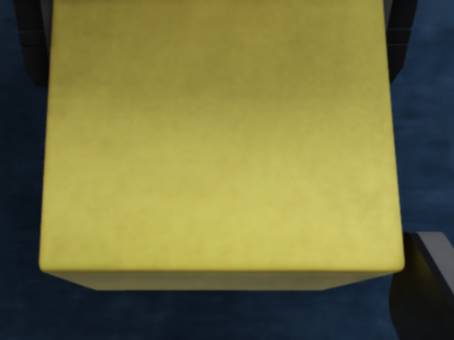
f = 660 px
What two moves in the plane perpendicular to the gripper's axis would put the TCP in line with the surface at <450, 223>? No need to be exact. Move 12 cm right and 7 cm down.
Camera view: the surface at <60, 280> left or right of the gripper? Left, as far as I can tell.
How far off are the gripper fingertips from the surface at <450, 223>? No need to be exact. That's about 18 cm.
